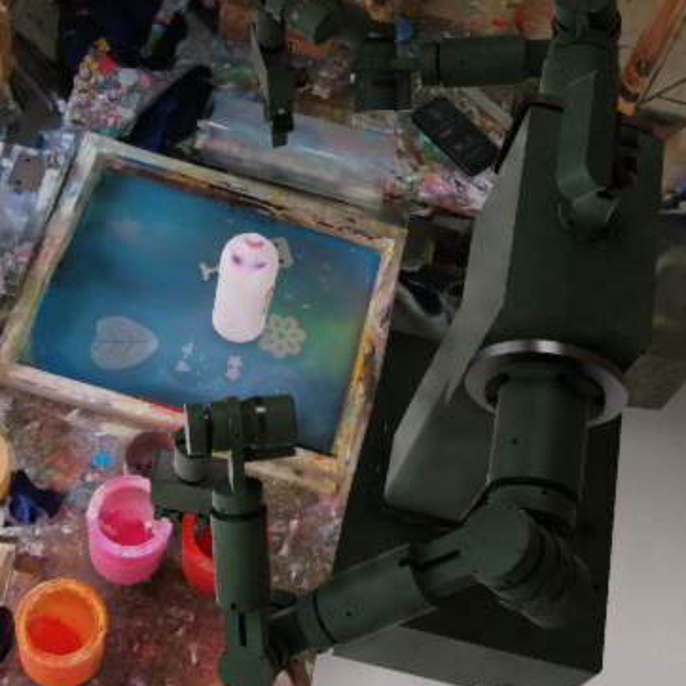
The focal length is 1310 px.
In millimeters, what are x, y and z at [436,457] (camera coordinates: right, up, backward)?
(147, -179, -2075)

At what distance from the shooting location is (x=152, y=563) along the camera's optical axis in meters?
1.794

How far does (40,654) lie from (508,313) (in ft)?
2.357

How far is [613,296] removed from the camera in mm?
1530

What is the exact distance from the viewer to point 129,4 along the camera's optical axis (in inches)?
87.79

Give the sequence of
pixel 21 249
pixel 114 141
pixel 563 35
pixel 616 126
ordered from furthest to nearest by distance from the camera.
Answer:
pixel 114 141 → pixel 21 249 → pixel 563 35 → pixel 616 126

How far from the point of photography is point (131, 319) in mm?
2025

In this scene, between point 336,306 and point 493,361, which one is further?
point 336,306

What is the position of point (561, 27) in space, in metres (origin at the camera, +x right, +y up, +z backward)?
(0.308, 0.444, -1.828)

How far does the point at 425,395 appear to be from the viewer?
6.771ft

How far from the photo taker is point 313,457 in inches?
76.33

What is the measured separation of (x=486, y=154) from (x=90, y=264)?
71.7 cm

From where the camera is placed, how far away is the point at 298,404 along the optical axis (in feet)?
6.587

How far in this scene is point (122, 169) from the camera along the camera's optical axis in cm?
214.4

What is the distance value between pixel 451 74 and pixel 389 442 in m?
0.705

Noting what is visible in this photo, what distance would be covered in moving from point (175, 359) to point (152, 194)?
30.3 cm

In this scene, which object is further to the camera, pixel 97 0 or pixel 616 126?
pixel 97 0
